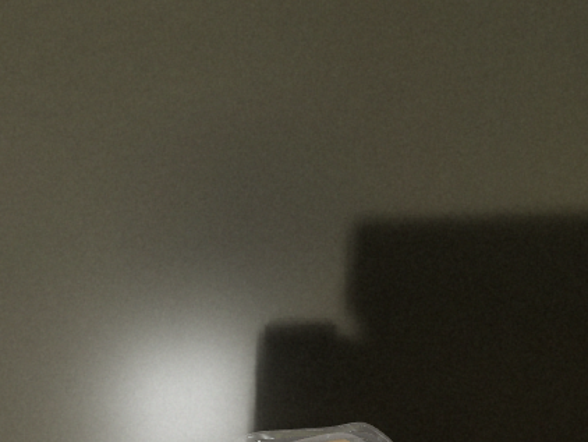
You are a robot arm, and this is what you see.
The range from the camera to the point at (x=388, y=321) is 18.2 centimeters.
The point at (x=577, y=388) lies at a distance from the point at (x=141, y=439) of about 12.9 centimeters.
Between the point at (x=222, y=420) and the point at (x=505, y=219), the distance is 10.5 centimeters.
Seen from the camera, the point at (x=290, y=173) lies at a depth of 19.3 centimeters.
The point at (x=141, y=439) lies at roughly 18.1 centimeters from the camera.
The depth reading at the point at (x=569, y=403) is 17.4 centimeters.
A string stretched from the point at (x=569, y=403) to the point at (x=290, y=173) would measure 10.7 centimeters.
